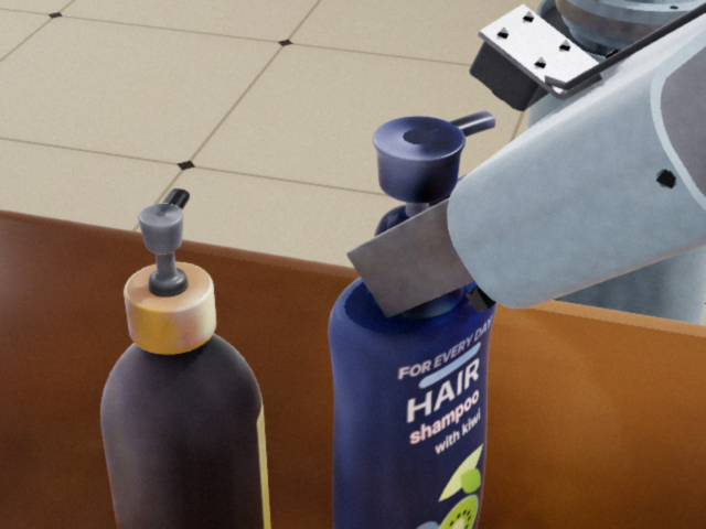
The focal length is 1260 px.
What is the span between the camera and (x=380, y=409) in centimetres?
49.9

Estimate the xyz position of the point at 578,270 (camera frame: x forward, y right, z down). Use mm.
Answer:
(348, 62, 2)

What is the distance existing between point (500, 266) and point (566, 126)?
0.047 m

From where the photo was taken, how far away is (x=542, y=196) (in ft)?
1.121

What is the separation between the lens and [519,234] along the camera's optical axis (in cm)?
35.2

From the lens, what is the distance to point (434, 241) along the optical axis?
0.448m

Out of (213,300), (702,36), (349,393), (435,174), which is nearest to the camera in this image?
(702,36)

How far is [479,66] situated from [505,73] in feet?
0.034

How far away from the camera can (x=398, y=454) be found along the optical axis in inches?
20.19

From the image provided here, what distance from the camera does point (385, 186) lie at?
1.541 ft

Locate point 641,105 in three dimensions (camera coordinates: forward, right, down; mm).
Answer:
(314, 72, -40)

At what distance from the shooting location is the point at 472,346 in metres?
0.509

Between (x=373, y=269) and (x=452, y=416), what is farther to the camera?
(x=452, y=416)

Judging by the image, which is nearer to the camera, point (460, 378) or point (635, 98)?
point (635, 98)

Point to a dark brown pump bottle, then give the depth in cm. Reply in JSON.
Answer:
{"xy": [209, 427], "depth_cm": 55.1}

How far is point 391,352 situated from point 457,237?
12.0 cm

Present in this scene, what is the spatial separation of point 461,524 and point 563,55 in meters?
0.237

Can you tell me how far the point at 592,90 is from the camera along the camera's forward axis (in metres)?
0.384
